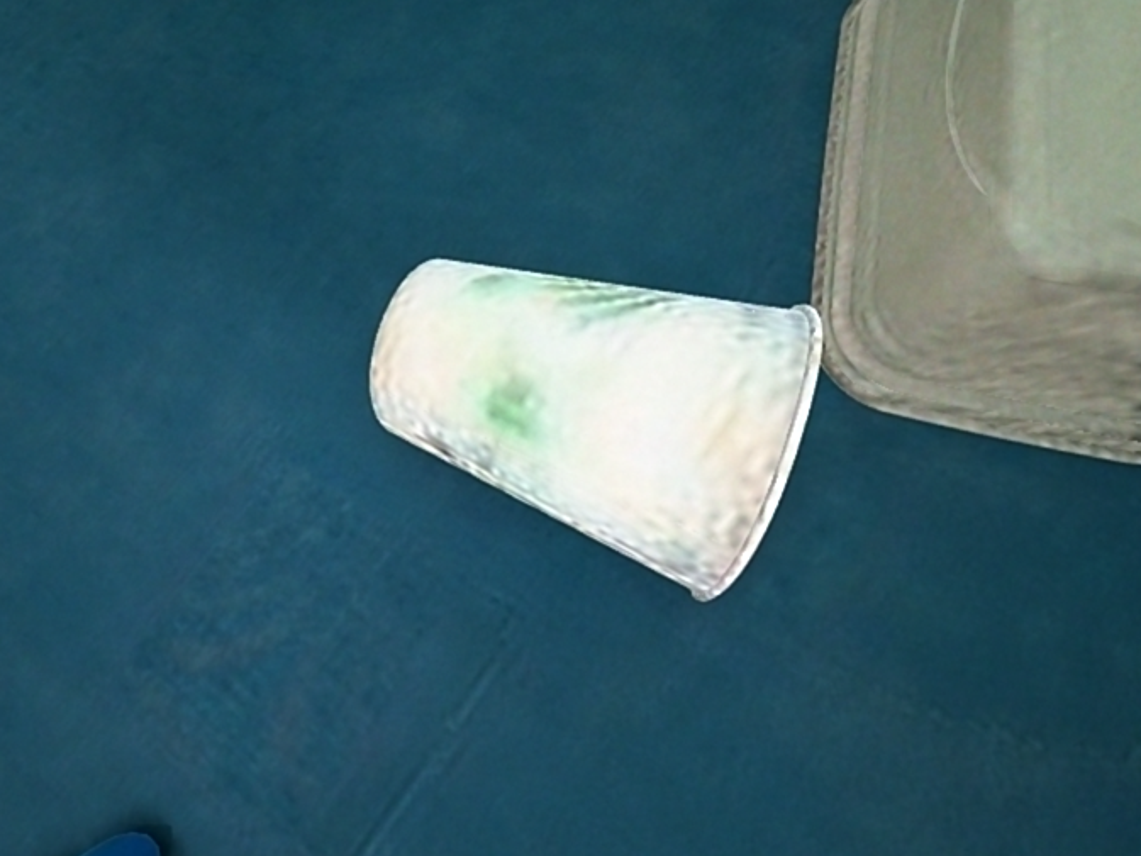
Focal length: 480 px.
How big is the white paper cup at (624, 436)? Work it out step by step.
Real size ≈ 9.4 cm
Edges: (373, 405), (795, 458)
Size in the image = sqrt((795 - 373)^2 + (458 - 405)^2) = 425 px
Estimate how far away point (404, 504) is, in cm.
15.6
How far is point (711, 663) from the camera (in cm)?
14.0
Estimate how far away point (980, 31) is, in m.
0.133
